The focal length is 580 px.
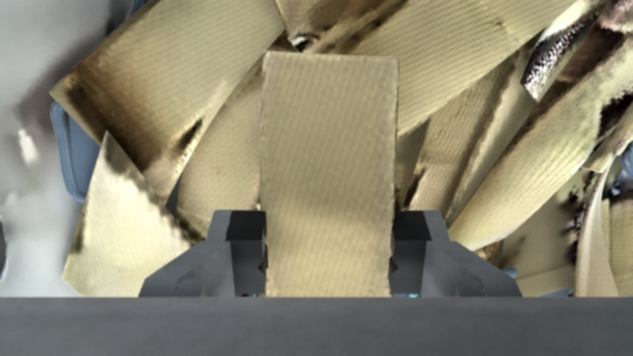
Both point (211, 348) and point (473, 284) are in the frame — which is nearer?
point (211, 348)

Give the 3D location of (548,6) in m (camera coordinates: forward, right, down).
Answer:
(0.191, 0.076, -0.056)

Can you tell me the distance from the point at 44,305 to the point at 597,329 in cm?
10.6

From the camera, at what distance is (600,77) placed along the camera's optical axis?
198 mm

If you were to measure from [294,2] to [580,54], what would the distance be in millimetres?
101

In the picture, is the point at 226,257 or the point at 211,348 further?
the point at 226,257

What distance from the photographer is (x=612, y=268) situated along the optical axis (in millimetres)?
258

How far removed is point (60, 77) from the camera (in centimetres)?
19.8

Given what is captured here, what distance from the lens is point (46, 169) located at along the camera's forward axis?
206 millimetres

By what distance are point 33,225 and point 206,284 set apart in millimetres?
102

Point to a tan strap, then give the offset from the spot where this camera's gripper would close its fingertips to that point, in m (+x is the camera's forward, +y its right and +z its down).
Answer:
(516, 174), offset (0.036, 0.068, -0.016)

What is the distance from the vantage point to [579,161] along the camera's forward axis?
0.203 meters

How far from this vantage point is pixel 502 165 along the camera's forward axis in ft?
0.673

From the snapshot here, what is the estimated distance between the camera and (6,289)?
0.709 ft

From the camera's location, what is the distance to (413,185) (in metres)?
0.205

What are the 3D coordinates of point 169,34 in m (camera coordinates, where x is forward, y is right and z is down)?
(0.190, -0.048, -0.047)

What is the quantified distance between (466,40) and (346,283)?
8.7 centimetres

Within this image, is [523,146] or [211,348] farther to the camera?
[523,146]
